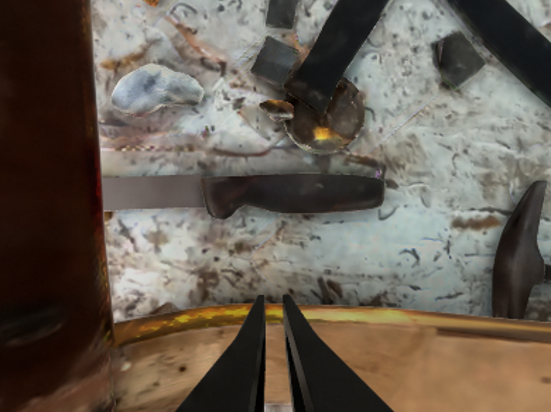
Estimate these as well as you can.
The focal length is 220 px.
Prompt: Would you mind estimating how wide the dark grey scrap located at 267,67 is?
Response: 32 mm

